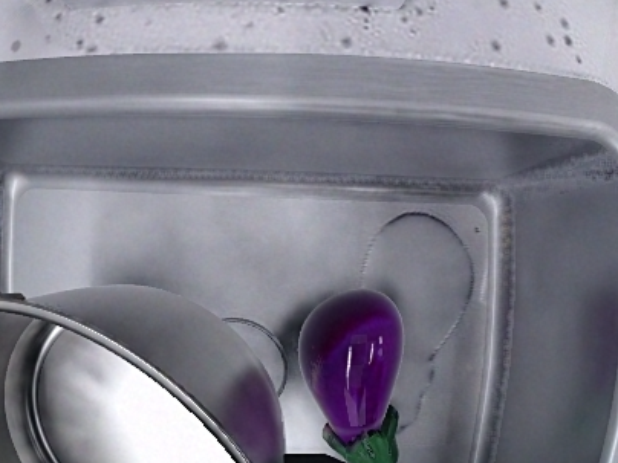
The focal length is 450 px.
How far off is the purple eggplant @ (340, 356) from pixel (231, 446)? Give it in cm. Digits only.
8.6
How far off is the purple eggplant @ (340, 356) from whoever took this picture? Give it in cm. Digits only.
14.4
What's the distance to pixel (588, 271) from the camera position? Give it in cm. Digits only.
11.8
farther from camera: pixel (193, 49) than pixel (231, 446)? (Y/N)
Y.
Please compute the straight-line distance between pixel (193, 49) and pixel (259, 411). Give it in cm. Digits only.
8.4
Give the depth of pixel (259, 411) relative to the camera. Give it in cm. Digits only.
8.9
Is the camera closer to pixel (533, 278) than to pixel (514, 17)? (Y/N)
N.
